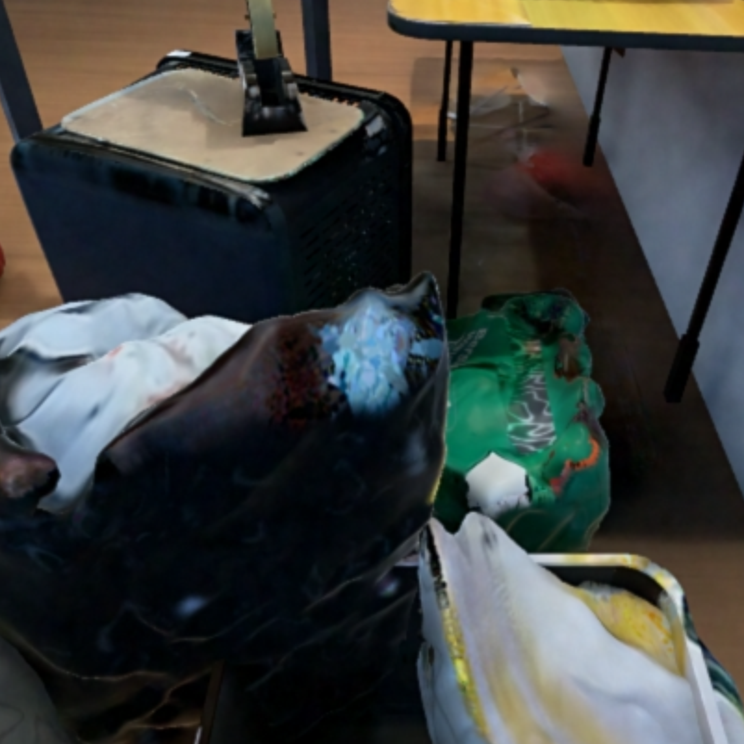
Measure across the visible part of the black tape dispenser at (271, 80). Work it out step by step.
True size ≈ 6.3 cm
Edges: (239, 83), (294, 79)
Apparent size = √((294 - 239)² + (83 - 79)²) = 55 px
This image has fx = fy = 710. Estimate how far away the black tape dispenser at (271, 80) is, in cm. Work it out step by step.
Distance from the camera = focal length · true size / apparent size = 710 · 6.3 / 55 = 81.3 cm
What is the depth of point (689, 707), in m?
0.60
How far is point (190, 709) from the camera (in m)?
0.64
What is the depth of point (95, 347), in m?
0.56
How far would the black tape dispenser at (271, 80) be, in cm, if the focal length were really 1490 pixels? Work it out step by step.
Distance from the camera = focal length · true size / apparent size = 1490 · 6.3 / 55 = 170.7 cm
